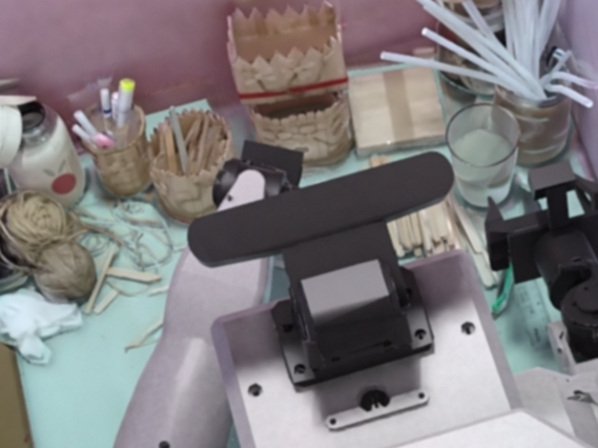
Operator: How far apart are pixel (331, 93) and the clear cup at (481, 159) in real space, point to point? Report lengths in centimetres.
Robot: Around 21 cm.
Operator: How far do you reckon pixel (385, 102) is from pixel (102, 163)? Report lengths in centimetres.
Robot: Around 34 cm.
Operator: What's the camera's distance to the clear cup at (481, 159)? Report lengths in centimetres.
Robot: Around 194 cm.
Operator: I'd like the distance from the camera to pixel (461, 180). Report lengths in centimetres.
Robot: Around 193 cm.
